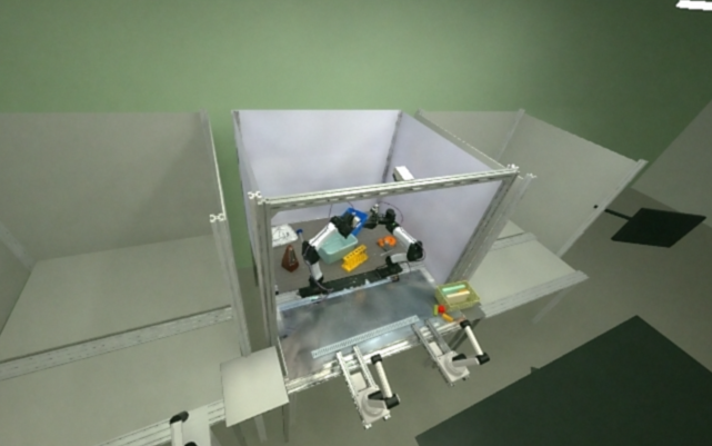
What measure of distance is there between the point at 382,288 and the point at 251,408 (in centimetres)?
107.2

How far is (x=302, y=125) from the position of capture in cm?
194.5

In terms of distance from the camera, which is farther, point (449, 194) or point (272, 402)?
point (449, 194)

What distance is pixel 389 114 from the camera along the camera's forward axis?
2.189 metres

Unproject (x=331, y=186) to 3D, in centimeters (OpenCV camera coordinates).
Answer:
(-21.2, -31.4, 238.2)

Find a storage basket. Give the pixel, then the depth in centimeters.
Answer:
[470,304], 192.0 centimeters

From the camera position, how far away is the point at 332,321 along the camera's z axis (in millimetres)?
1710

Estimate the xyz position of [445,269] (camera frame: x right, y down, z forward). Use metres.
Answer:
(0.651, 0.340, 2.024)

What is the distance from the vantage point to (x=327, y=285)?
74.88 inches

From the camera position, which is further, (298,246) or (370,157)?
(370,157)

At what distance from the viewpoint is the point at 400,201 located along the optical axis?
2406 millimetres

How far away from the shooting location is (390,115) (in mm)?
2199

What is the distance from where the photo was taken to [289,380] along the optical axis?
1.407 metres

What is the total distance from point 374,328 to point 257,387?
29.13 inches

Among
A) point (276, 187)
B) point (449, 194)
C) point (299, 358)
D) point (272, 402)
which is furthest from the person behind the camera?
point (276, 187)

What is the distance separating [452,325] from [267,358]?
3.897 feet

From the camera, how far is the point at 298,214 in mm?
2415

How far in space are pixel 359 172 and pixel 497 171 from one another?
1.214 meters
